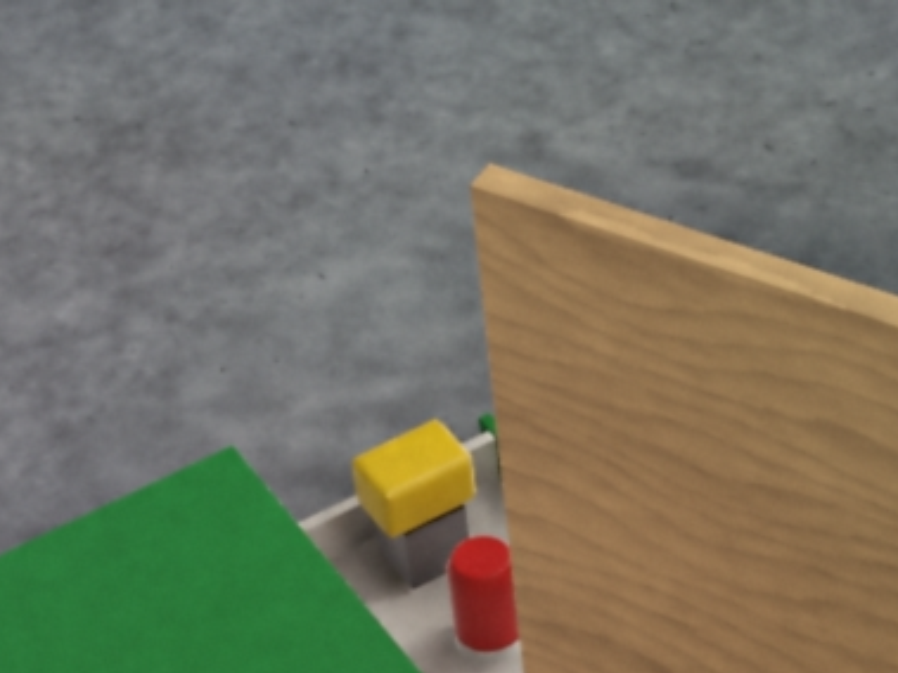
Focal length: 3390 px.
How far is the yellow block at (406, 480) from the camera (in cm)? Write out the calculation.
Actual span ≈ 2.6 cm
Edge pixels: (360, 504), (466, 451)
Apparent span = √((466 − 360)² + (504 − 451)²) = 119 px
Distance from the camera = focal length × actual span / apparent span = 3390 × 2.6 / 119 = 74.1 cm
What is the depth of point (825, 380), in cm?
41.4
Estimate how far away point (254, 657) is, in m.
0.661
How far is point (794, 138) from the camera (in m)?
0.828
